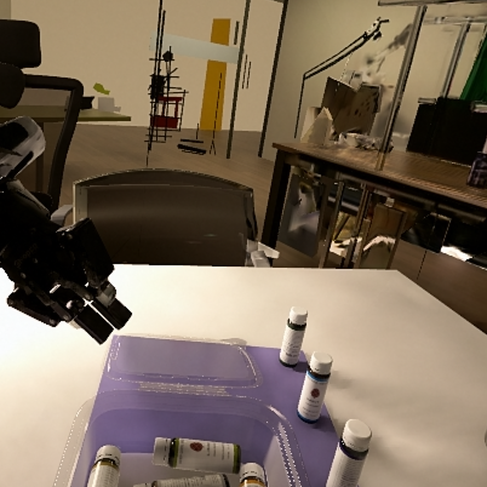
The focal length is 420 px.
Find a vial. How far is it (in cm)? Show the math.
Pixel: (342, 485)
Endpoints: (332, 466), (360, 474)
Size in the image = √((360 − 332)² + (474 − 466)²) = 29 px
Actual size ≈ 2.3 cm
Distance from the camera = focal length × actual size ÷ size in the image = 420 × 2.3 ÷ 29 = 33.3 cm
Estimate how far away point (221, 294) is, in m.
0.694
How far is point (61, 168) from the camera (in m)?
1.635
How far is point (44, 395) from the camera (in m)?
0.442
